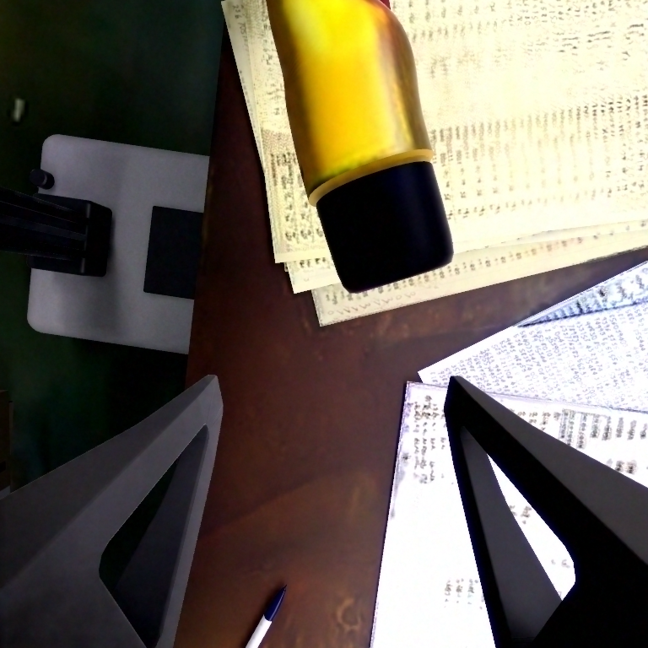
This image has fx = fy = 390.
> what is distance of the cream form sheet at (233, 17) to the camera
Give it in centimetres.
25.8 centimetres
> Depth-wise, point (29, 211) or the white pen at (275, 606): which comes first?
The white pen at (275, 606)
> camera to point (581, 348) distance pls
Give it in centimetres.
27.3 centimetres
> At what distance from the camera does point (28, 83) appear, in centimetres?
107.4 centimetres
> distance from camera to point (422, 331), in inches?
10.9 inches
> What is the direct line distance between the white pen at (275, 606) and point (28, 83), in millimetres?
1404 millimetres
